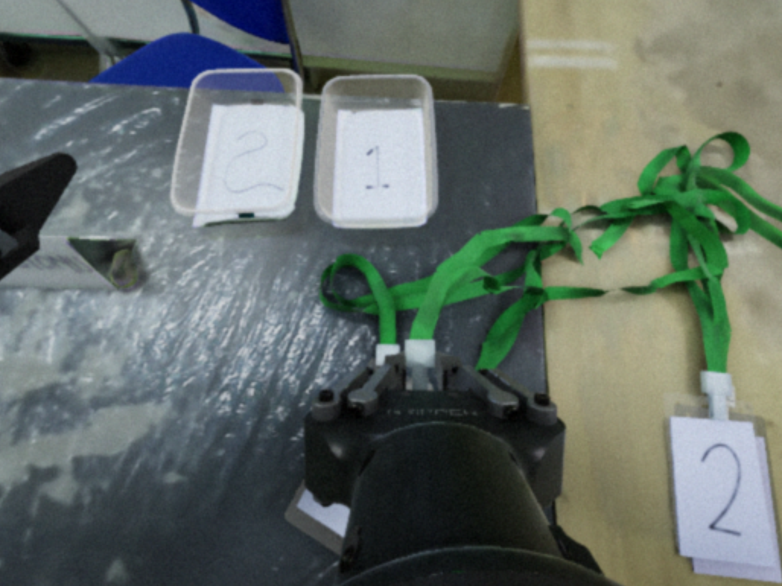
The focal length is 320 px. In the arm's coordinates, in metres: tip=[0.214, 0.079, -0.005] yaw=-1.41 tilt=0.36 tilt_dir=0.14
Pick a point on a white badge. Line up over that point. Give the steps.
White badge: at (741, 519)
Where the gripper would land: (415, 357)
Gap right in the image: about 0.261 m
Gap up in the image: about -0.123 m
Image right, in the arm's axes = (cos(yaw), sin(yaw)) = (cos(-1.41), sin(-1.41)) = (0.160, -0.987)
Image up, in the arm's axes = (-sin(yaw), cos(yaw)) = (0.987, 0.160)
Move = gap right * image right + gap up * image up = 0.261 * (0.160, -0.987) + (-0.123) * (0.987, 0.160) = (-0.080, -0.277) m
Goal = tip + move = (0.214, 0.079) + (-0.080, -0.277) = (0.134, -0.198) m
Length of the move = sqrt((-0.080)^2 + (-0.277)^2) = 0.288 m
Lined up before the move (within 0.02 m)? 0.288 >= 0.02, so no
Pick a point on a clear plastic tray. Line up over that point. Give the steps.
Clear plastic tray: at (248, 169)
Where the gripper would land: (415, 357)
Gap right in the image: about -0.183 m
Gap up in the image: about 0.197 m
Image right, in the arm's axes = (cos(yaw), sin(yaw)) = (cos(-1.41), sin(-1.41)) = (0.160, -0.987)
Image up, in the arm's axes = (-sin(yaw), cos(yaw)) = (0.987, 0.160)
Move = gap right * image right + gap up * image up = -0.183 * (0.160, -0.987) + 0.197 * (0.987, 0.160) = (0.165, 0.212) m
Goal = tip + move = (0.214, 0.079) + (0.165, 0.212) = (0.379, 0.291) m
Length of the move = sqrt(0.165^2 + 0.212^2) = 0.269 m
Lined up before the move (within 0.02 m)? 0.269 >= 0.02, so no
